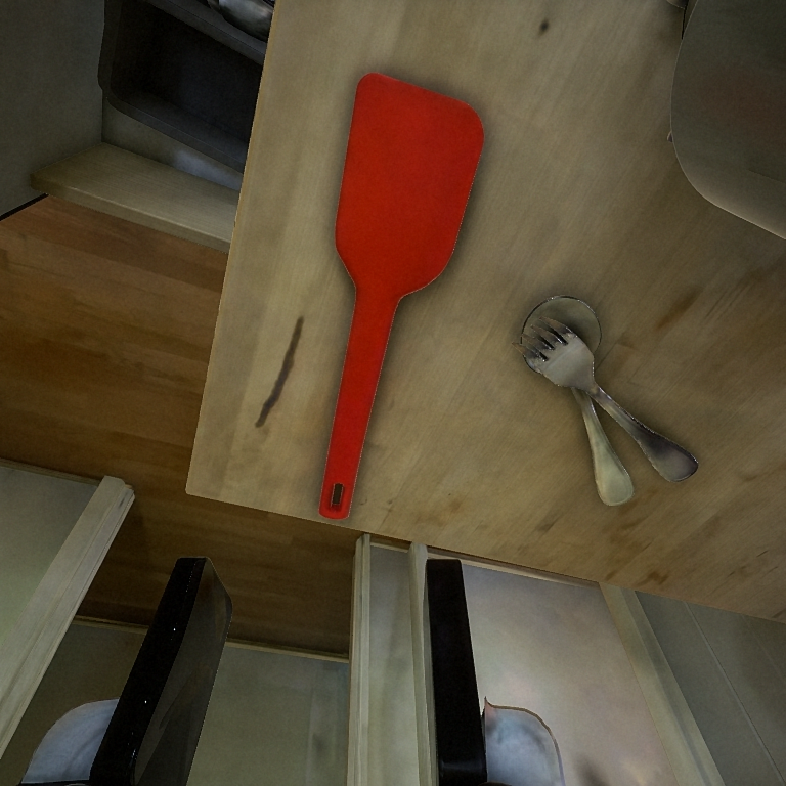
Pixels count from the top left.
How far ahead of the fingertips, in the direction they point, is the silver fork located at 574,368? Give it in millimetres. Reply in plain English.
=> The axial distance from the jaws to the silver fork located at 574,368 is 160 millimetres.
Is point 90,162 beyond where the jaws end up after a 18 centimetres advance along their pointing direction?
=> yep
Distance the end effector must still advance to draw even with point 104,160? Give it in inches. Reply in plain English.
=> The forward offset of point 104,160 from the gripper's fingertips along the gripper's pointing direction is 12.5 inches.
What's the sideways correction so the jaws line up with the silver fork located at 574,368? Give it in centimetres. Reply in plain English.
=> The arm's lateral step to align the jaws with the silver fork located at 574,368 is 11.6 centimetres to the right.
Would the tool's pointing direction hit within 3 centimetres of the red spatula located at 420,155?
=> nope
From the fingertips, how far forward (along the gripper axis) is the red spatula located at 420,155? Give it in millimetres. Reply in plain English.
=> Projected onto the approach axis, the distance from the fingertips to the red spatula located at 420,155 comes to 159 millimetres.
